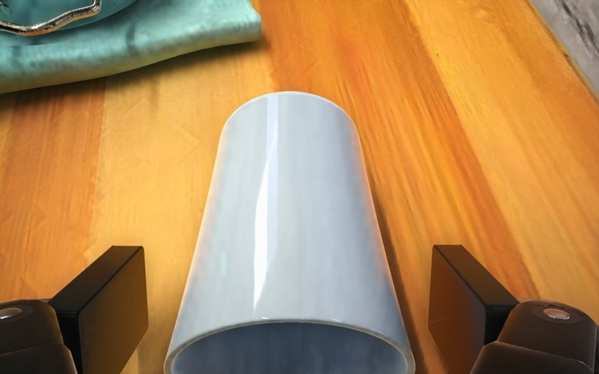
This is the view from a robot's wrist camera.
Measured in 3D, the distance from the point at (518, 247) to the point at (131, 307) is 0.104 meters.
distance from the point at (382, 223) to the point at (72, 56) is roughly 0.115 meters
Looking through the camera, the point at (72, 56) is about 0.177 meters away.
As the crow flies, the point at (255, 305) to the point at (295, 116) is 0.053 meters.
